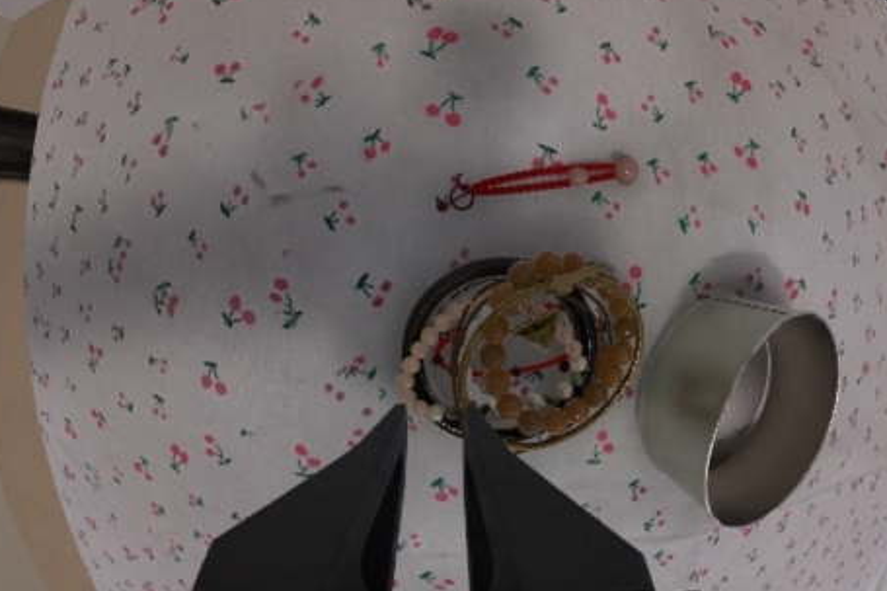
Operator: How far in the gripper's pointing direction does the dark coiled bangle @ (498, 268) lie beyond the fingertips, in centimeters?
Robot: 4.2 cm from the fingertips.
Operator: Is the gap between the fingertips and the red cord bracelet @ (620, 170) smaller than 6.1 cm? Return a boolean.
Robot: False
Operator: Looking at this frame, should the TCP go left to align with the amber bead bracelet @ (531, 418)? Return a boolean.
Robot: False
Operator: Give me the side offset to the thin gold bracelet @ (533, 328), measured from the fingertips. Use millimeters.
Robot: 31 mm right, approximately.
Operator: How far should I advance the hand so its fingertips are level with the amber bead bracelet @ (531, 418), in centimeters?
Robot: Around 1.8 cm forward.
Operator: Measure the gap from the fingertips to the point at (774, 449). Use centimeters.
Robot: Close to 18.9 cm.
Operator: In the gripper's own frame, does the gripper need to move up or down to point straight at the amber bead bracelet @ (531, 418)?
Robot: It's down in the gripper's frame.
